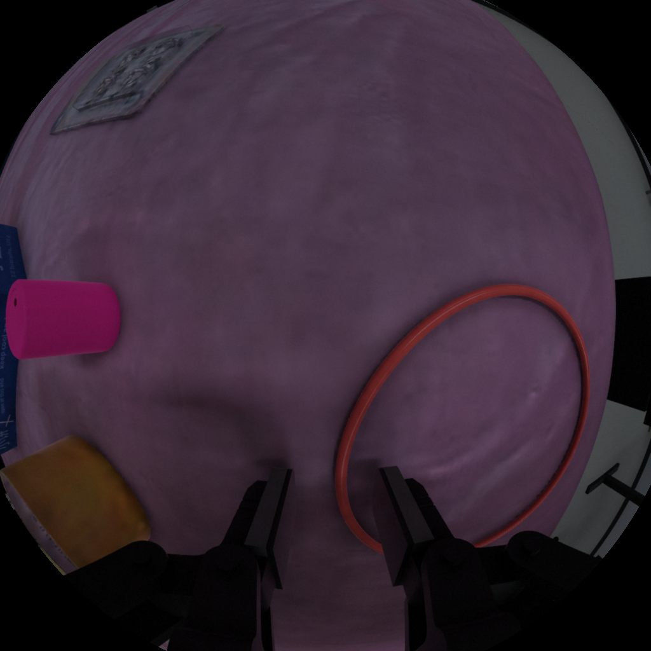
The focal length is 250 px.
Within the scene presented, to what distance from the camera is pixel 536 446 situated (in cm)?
8.4

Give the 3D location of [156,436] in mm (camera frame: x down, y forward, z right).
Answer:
(49, 84, -74)

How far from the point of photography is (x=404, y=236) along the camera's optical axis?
8.1 cm

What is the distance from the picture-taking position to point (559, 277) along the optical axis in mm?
81

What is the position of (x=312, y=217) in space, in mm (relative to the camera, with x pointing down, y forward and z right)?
(-37, 81, -4)

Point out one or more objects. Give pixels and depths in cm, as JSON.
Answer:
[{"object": "pink cup", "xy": [75, 322], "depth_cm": 5.7}]

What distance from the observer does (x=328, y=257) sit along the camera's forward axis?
0.266 ft

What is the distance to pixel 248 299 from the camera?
0.082 metres

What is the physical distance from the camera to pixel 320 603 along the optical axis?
0.090 meters

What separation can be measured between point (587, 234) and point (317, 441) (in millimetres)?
180

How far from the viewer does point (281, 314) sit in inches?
3.23

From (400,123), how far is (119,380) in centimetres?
16.6

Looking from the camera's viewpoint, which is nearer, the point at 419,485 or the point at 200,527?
the point at 419,485

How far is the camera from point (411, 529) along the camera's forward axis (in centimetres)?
4.3

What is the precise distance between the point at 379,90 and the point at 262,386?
138 mm

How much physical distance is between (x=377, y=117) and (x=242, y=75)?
3.01 inches
